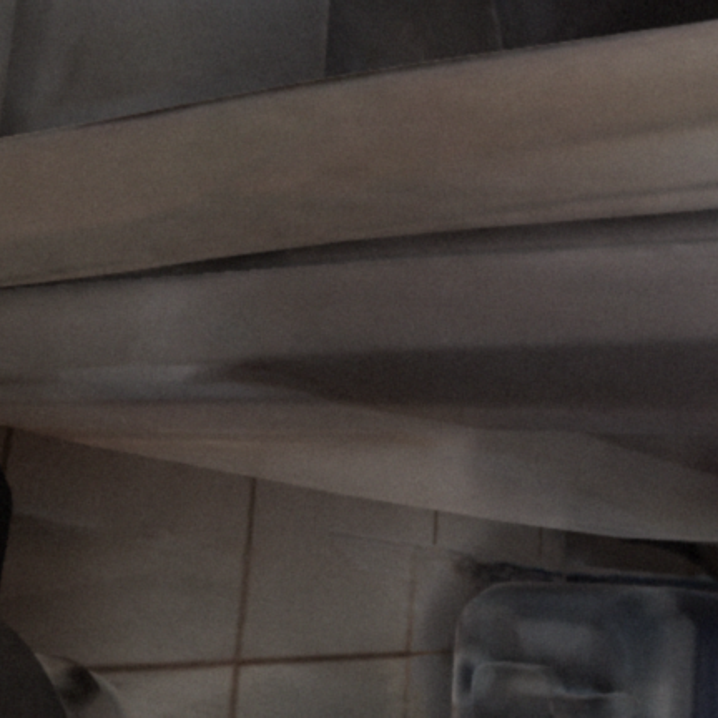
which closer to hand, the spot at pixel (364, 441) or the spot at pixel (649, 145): the spot at pixel (649, 145)
